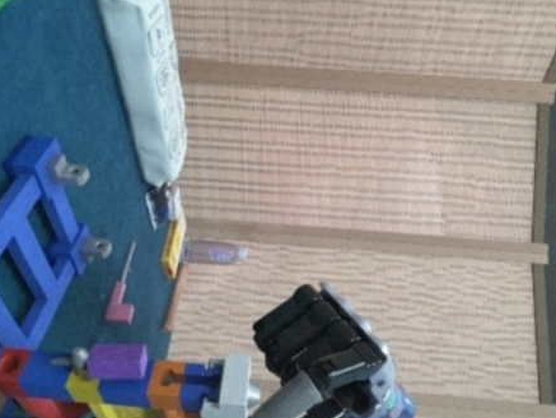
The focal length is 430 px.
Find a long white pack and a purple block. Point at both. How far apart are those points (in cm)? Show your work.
Long white pack: pixel (134, 15), depth ≈ 53.2 cm
Purple block: pixel (102, 356), depth ≈ 23.5 cm
Gap in the image plane ≈ 32.6 cm
Depth gap = 53.2 - 23.5 = 29.7 cm
Straight-line distance = √(gap in the image plane² + depth gap²) = √(32.6² + 29.7²) = 44.1 cm
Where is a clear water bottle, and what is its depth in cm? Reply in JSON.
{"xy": [220, 256], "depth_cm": 106.4}
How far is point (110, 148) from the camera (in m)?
0.606
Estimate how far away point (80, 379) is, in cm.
24.5
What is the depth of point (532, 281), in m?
1.288
